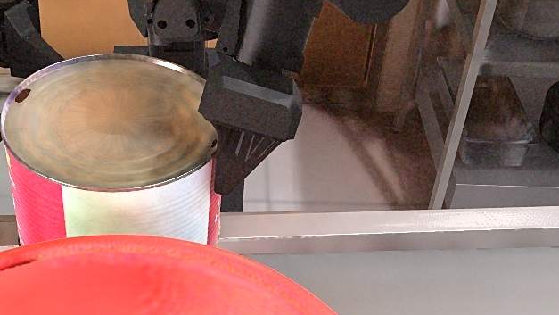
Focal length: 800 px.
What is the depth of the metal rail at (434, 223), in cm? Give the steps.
Real size ~ 3.6 cm
Opposite edges: (434, 209), (435, 249)
Apparent size = sqrt((435 - 434)**2 + (249 - 209)**2) = 40 px
Depth = focal length * real size / apparent size = 800 * 3.6 / 40 = 72.0 cm
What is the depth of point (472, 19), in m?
1.641
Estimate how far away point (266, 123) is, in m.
0.488
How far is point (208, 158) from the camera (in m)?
0.542
